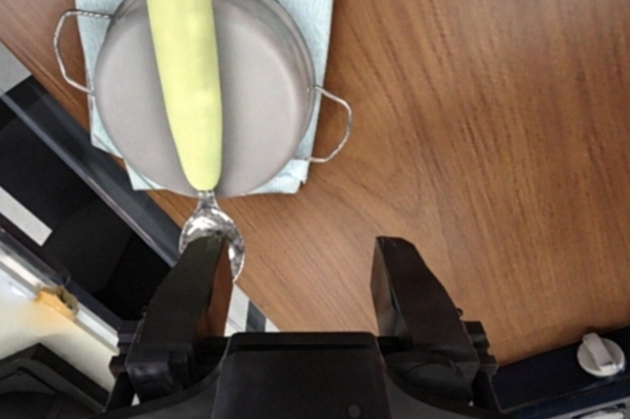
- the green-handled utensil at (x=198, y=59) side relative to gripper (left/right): left
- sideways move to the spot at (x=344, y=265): right by 29 millimetres
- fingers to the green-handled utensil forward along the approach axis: 42 millimetres
